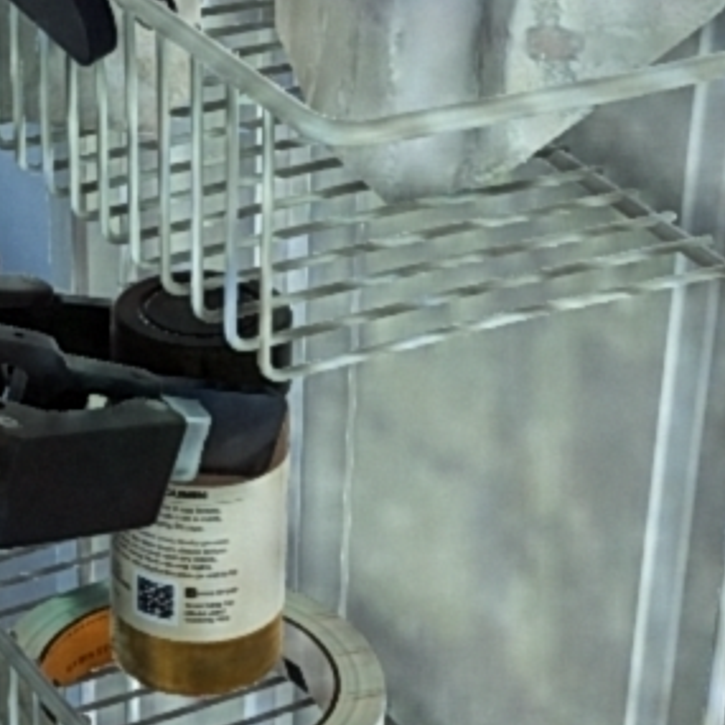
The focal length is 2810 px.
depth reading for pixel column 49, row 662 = 30 inches
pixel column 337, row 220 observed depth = 23 inches
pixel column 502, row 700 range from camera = 29 inches
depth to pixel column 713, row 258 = 23 inches
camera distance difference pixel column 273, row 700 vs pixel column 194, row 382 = 8 inches
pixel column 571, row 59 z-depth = 23 inches
